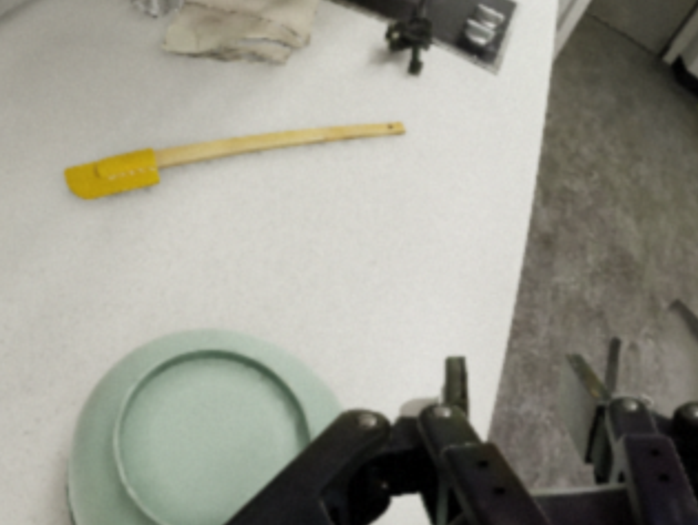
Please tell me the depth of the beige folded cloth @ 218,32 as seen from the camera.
45.4 cm
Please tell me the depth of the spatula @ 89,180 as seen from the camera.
32.9 cm
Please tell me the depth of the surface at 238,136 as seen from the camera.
39.6 cm
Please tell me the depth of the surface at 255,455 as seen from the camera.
18.1 cm
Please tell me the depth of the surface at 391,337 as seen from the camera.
32.3 cm
